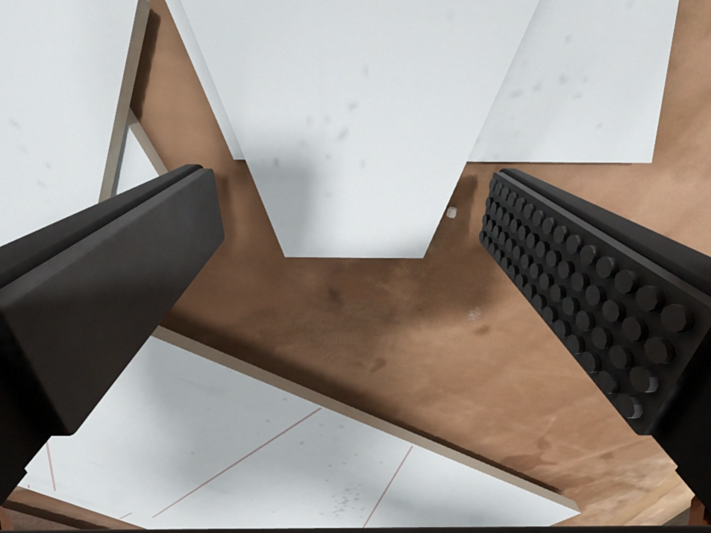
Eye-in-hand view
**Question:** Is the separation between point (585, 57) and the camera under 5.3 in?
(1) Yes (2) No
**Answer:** 1

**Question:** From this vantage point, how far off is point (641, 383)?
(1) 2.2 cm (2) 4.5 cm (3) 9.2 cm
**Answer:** 2

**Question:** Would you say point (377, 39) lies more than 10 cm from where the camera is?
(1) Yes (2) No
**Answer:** 2

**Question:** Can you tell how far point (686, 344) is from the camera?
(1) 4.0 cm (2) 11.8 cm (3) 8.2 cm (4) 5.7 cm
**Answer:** 1

